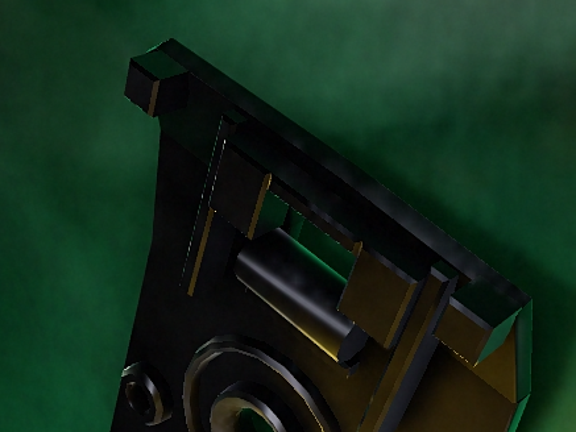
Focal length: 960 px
what is distance of point (210, 227) to the camera
=> 7.8 centimeters
Which has the larger distance to the camera, point (369, 253) or point (194, 386)?
=> point (194, 386)
Depth of point (363, 295) from the viewer?
=> 6.8 centimeters
Point (372, 224) — depth?
=> 6.8 centimeters
